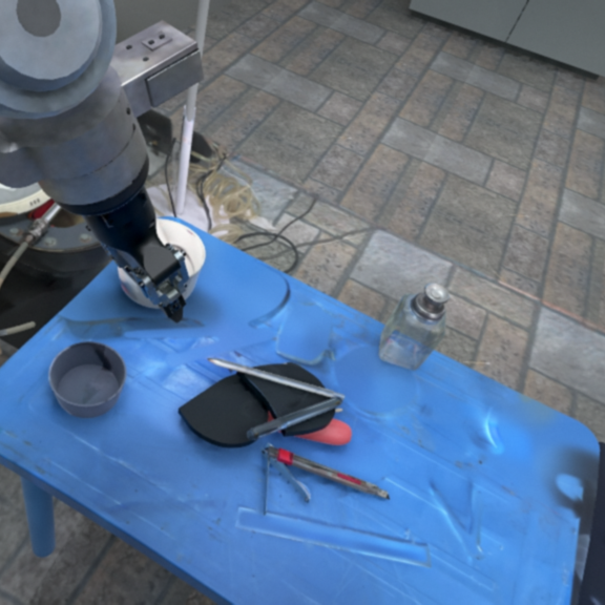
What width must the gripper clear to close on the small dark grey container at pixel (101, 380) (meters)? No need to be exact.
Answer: 0.08
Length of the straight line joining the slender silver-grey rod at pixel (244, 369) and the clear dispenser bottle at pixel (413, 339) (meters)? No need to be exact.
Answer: 0.21
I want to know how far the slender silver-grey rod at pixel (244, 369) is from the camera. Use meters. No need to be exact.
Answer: 0.64
